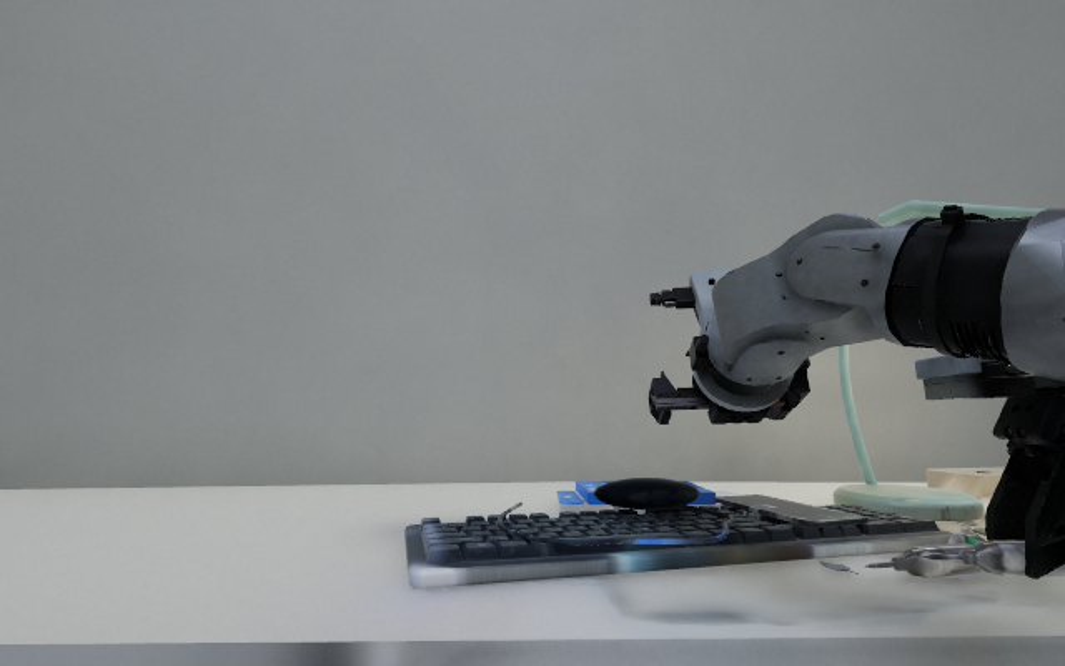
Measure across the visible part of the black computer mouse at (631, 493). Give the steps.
True size ~ 10.0 cm
Endpoints: (592, 493), (700, 493)
Size in the image = 700 - 592 = 108 px
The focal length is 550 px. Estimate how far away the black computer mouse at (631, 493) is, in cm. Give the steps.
Distance = focal length * true size / size in the image = 550 * 10.0 / 108 = 50.9 cm
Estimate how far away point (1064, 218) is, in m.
0.20
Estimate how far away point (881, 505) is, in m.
0.58
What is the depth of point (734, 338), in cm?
30.5
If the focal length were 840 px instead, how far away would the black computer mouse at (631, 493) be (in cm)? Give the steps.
Distance = focal length * true size / size in the image = 840 * 10.0 / 108 = 77.8 cm
